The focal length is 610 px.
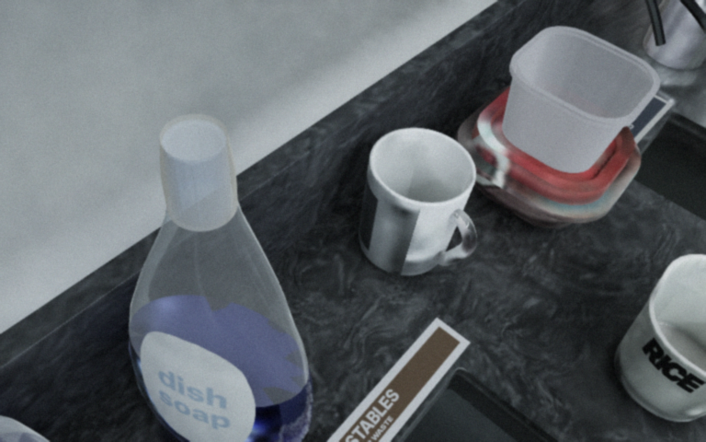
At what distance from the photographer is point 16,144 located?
0.907ft

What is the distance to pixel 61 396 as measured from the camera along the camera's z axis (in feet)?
1.265

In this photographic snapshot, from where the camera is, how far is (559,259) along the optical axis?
0.547 metres

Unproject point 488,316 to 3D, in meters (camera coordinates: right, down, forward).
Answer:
(0.112, 0.078, 0.501)

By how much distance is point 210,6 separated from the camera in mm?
321

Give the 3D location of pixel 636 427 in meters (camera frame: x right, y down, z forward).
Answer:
(0.211, 0.154, 0.453)

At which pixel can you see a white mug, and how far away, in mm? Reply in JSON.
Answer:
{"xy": [409, 224], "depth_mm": 458}

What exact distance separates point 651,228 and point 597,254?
0.235 ft

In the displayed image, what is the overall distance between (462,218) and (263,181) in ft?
0.488

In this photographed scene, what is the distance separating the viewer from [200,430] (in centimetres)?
35.1

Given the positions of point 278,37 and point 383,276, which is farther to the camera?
point 383,276

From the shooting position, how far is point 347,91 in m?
0.486

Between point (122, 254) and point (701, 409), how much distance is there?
0.408m

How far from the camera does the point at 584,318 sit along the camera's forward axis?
0.510 m

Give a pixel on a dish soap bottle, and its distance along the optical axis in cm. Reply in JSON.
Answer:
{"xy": [232, 303], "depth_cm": 26.5}

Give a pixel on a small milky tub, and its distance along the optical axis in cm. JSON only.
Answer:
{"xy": [564, 119], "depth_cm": 48.3}

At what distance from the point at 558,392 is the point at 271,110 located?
30.0 cm

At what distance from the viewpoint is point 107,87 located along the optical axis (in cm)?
29.8

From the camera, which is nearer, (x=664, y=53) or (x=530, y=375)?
(x=530, y=375)

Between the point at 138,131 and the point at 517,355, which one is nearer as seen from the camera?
the point at 138,131
